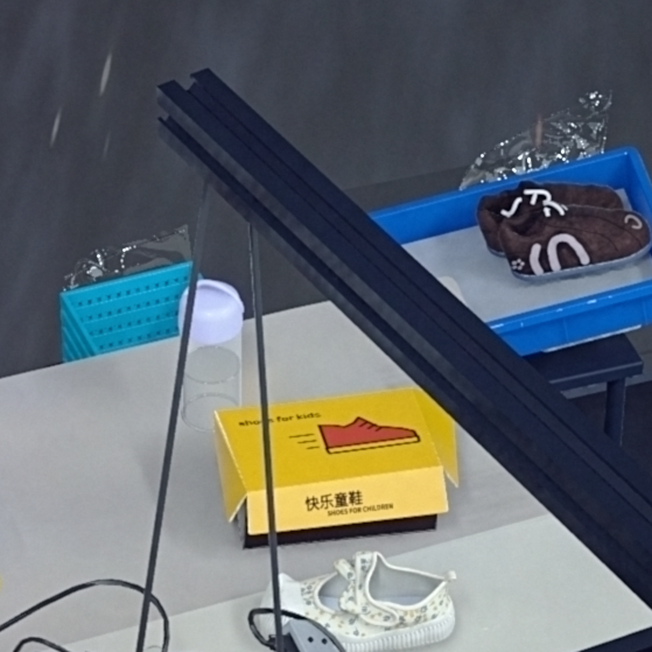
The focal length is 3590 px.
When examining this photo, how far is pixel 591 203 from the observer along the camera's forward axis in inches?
159.70

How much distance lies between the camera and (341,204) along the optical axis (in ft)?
7.222

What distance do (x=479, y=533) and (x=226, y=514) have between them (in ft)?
0.824

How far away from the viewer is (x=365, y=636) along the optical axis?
11.075 feet

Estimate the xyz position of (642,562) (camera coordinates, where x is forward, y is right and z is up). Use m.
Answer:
(1.966, 0.173, -0.130)

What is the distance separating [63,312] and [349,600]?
27.02 inches

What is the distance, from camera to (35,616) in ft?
11.272

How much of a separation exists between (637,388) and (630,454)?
130 mm

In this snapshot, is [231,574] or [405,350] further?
[231,574]

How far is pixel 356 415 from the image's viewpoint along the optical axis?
354.7cm

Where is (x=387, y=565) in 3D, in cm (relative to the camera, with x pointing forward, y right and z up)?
(340.2, 5.9, -22.7)

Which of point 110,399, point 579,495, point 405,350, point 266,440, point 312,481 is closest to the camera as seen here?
point 579,495

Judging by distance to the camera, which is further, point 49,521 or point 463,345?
point 49,521

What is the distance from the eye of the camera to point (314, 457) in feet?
11.469

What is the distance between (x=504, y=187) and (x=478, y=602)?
785mm

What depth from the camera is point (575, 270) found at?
4003mm

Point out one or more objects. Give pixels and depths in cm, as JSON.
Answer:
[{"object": "brown shoe", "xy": [532, 238], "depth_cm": 398.5}]

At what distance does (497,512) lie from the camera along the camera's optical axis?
3559mm
